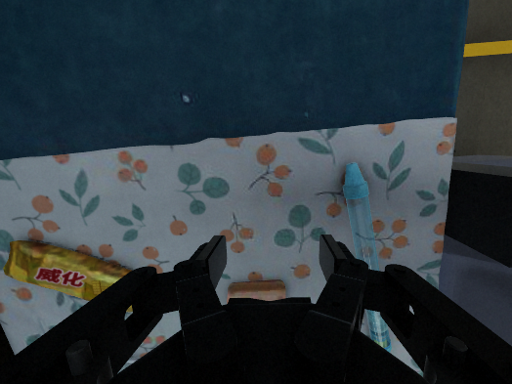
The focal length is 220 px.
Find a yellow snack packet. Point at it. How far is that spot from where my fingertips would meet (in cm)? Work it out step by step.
Where the fingertips would meet: pixel (272, 249), depth ≈ 15.1 cm
Yellow snack packet: pixel (87, 271), depth ≈ 31.5 cm
Ahead = object depth − fingertip depth = 31.5 − 15.1 = 16.4 cm
Right of the fingertips ≈ -26.7 cm
Down from the fingertips ≈ 6.6 cm
Distance = √(ahead² + right² + down²) = √(16.4² + (-26.7)² + 6.6²) = 32.0 cm
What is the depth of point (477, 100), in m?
0.951
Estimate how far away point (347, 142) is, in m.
0.299
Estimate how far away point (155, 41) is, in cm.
26.9
